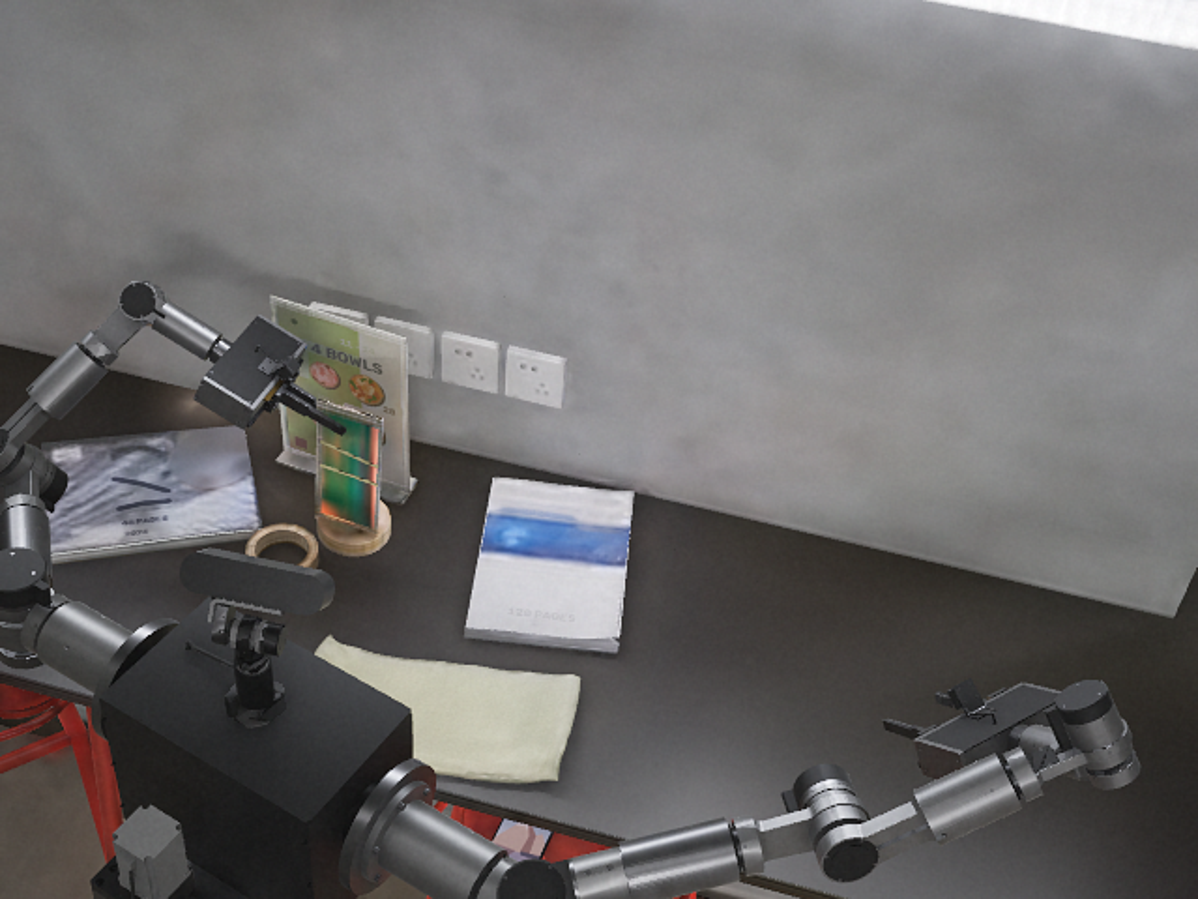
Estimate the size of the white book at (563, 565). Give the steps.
Actual size ≈ 21.4 cm
Opposite edges: (477, 557), (624, 572)
Size in the image = sqrt((624 - 477)^2 + (572 - 557)^2) = 148 px
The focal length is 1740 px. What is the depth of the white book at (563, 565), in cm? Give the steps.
Depth = focal length * actual size / size in the image = 1740 * 21.4 / 148 = 251.6 cm
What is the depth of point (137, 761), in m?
1.918
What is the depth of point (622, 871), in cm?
174.5
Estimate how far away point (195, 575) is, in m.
1.790
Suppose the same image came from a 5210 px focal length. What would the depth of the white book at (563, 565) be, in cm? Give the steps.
Depth = focal length * actual size / size in the image = 5210 * 21.4 / 148 = 753.3 cm
